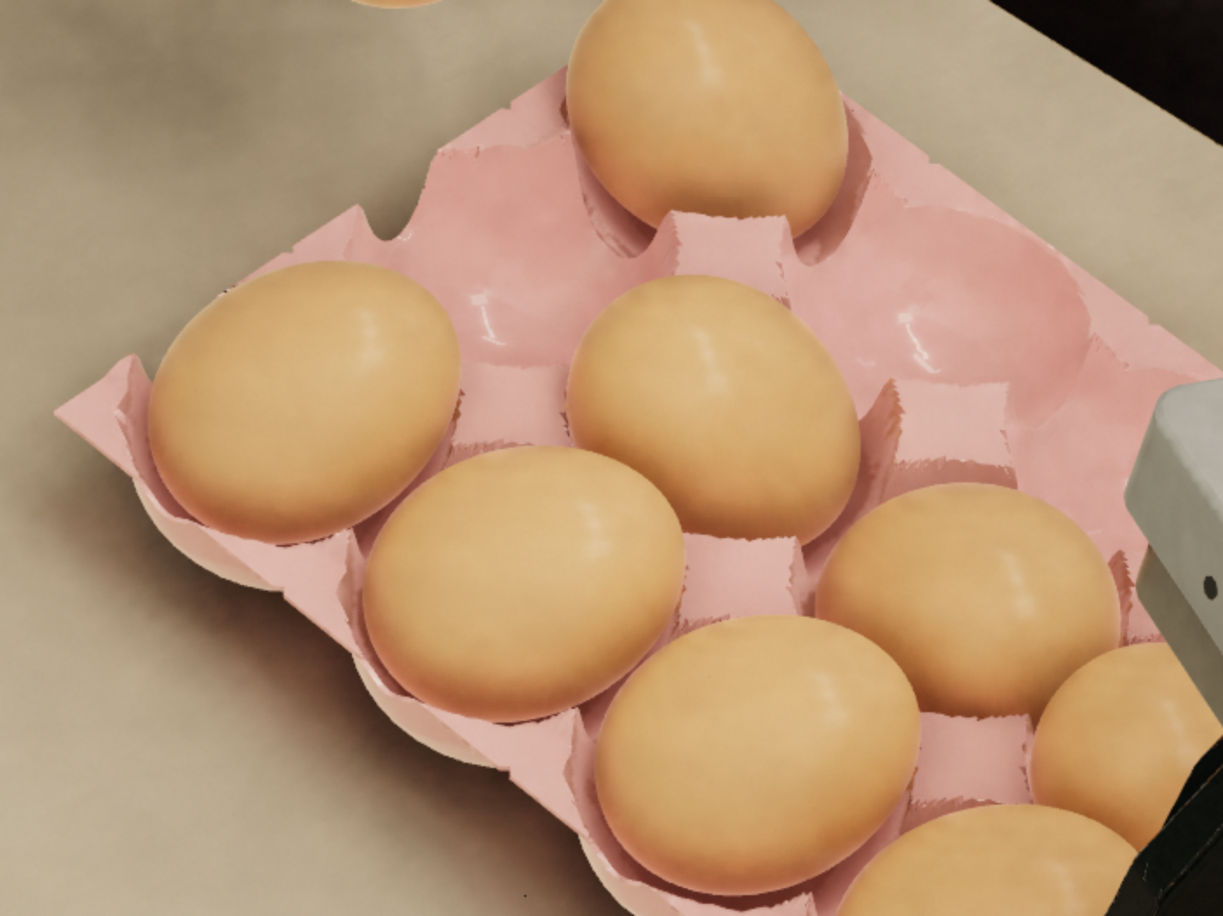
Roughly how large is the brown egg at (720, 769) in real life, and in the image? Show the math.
True size ≈ 4.8 cm
Edges: (609, 825), (905, 677)
Size in pixels = sqrt((905 - 609)^2 + (825 - 677)^2) = 331 px
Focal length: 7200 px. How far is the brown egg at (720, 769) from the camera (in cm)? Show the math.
Distance = focal length * true size / size in pixels = 7200 * 4.8 / 331 = 104.4 cm
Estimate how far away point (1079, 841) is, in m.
1.006
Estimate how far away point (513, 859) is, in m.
1.060
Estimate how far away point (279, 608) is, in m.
1.086
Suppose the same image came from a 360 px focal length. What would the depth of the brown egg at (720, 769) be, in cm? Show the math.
Distance = focal length * true size / size in pixels = 360 * 4.8 / 331 = 5.2 cm
